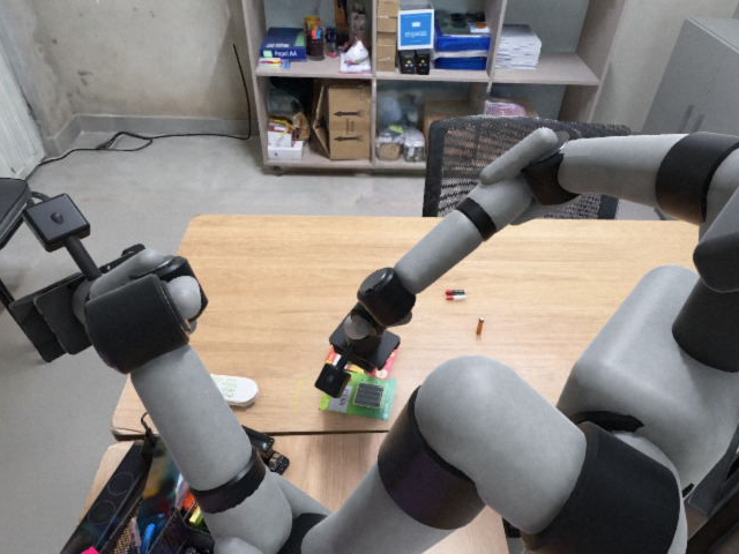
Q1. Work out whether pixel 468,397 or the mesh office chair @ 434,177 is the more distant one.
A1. Looks like the mesh office chair @ 434,177.

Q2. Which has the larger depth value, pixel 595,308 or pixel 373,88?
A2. Pixel 373,88, it's more distant.

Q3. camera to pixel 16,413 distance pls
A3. The depth is 1.77 m.

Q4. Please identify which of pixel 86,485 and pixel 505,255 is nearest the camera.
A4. Pixel 505,255 is nearer the lens.

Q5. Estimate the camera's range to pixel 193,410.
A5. 0.44 m from the camera.

